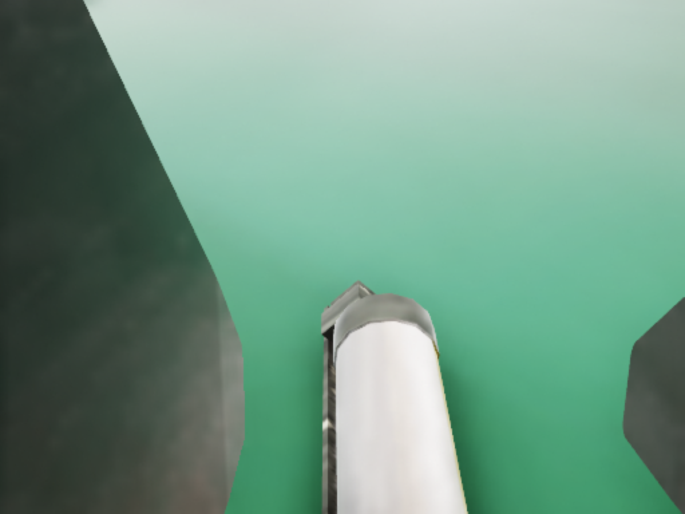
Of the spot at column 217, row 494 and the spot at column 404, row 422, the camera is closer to the spot at column 217, row 494.
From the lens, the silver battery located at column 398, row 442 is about 9.2 cm away.
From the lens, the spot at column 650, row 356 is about 7.8 cm away.
